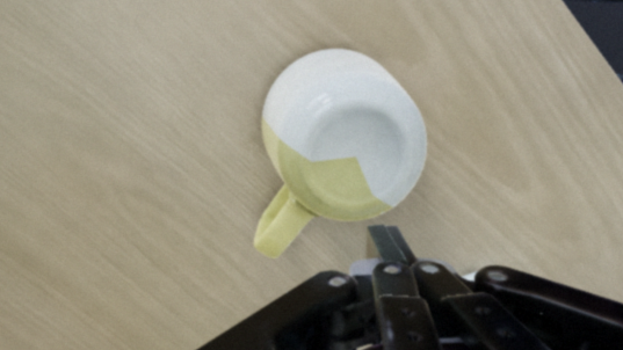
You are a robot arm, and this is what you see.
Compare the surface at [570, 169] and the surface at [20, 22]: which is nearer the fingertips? The surface at [570, 169] is closer.
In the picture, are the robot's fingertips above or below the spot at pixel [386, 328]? The robot's fingertips appear above the spot at pixel [386, 328] in the picture.
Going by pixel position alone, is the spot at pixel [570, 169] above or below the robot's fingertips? The spot at pixel [570, 169] appears above the robot's fingertips in the shot.
